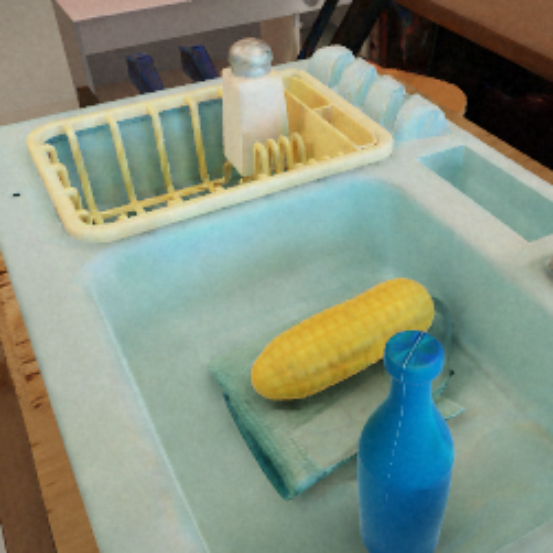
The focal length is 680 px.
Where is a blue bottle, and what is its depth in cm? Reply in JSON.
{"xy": [399, 479], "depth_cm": 21.9}
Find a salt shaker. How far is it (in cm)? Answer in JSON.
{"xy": [258, 95], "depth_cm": 40.3}
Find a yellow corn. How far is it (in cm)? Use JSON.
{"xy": [355, 329], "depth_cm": 29.8}
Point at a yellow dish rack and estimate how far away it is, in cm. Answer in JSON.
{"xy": [338, 124], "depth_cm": 41.6}
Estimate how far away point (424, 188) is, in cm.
35.4
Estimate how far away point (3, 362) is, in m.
0.396
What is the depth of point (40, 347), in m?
0.268
